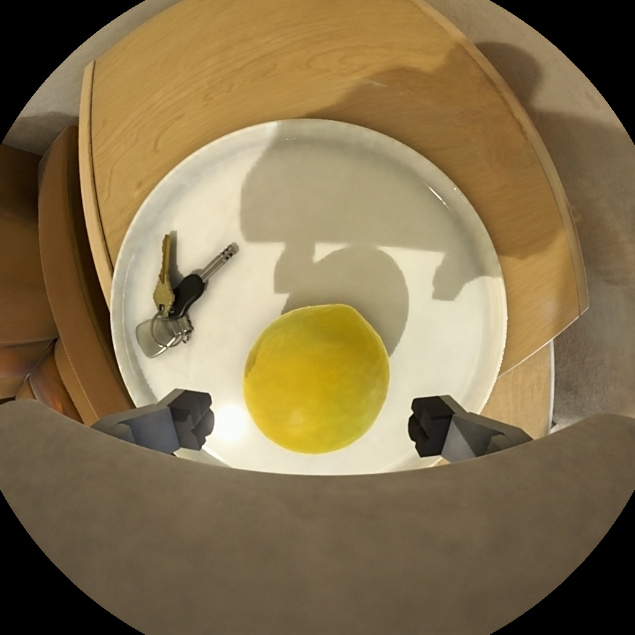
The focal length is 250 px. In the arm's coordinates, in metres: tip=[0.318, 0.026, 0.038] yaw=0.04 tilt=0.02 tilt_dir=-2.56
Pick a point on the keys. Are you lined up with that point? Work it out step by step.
Keys: at (163, 336)
Spot straight below the gripper: (315, 361)
Offset right in the picture ≈ -0.102 m
Offset up in the picture ≈ 0.012 m
Picture right, in the arm's axes = (cos(yaw), sin(yaw)) = (cos(0.04), sin(0.04)) = (0.999, 0.040)
Picture up, in the arm's axes = (-sin(yaw), cos(yaw)) = (-0.040, 0.999)
Move = offset right × picture right + offset up × picture up = -0.102 × (0.999, 0.040) + 0.012 × (-0.040, 0.999) = (-0.102, 0.008) m
New position = tip + move = (0.318, 0.026) + (-0.102, 0.008) = (0.216, 0.034) m
Length of the move = √((-0.102)² + 0.008²) = 0.102 m
Lined up (within 0.02 m)? 0.102 ≥ 0.02, so no
